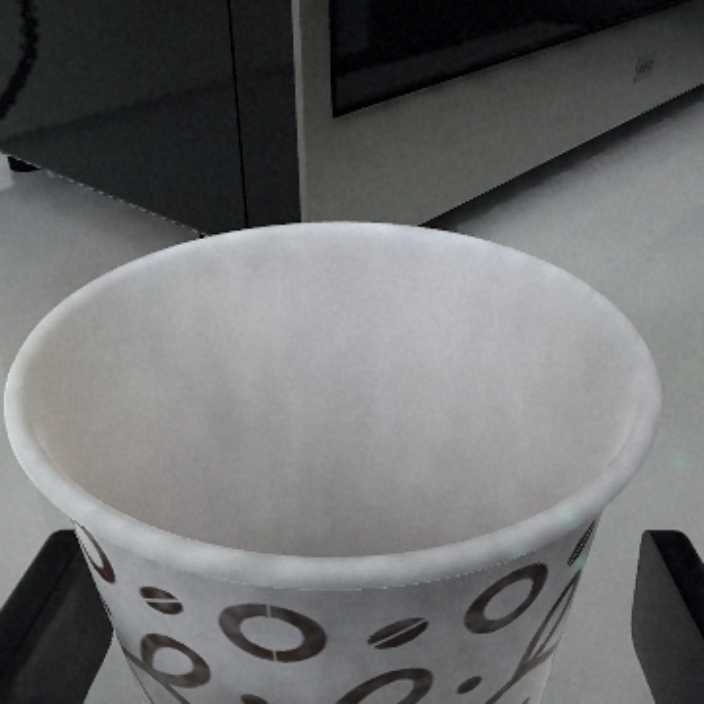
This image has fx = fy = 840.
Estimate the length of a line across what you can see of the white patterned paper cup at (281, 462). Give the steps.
True size ≈ 7.1 cm
Opposite edges: (20, 462), (642, 462)
Apparent size = 642 − 20 = 622 px
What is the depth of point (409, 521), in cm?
17.9
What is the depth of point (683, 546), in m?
0.13
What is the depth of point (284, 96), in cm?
30.8
